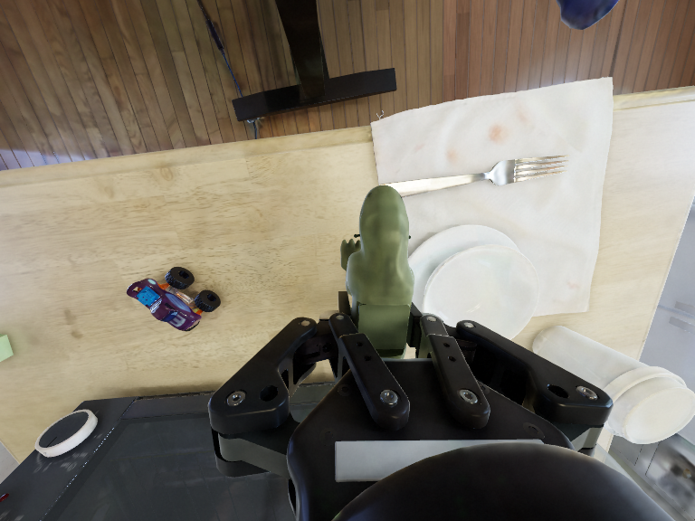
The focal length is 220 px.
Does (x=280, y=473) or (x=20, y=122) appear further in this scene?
(x=20, y=122)

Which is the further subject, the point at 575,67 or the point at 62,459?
the point at 575,67

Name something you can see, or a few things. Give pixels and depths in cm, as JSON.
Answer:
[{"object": "silver fork", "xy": [501, 173], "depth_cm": 25.9}, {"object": "green toy animal", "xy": [375, 260], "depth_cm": 12.4}, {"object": "toy truck", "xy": [171, 307], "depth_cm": 24.0}]

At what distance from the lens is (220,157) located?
0.243 meters

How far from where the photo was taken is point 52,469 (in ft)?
0.752

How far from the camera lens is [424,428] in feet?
0.217

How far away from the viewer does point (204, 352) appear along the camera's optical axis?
31.1 cm

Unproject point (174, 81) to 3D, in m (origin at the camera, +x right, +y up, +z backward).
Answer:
(-0.740, 0.763, -0.953)

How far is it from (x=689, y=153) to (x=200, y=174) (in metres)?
0.577

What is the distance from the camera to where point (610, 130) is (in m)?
0.254

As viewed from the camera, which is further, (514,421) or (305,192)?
(305,192)

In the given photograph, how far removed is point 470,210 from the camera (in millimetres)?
270

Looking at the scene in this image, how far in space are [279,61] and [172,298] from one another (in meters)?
1.143

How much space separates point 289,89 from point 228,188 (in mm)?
871

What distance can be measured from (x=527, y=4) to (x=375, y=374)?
1601 millimetres

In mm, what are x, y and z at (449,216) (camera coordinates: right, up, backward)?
(124, 54, -273)

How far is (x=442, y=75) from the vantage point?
1001mm

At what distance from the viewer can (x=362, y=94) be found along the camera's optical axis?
901 millimetres
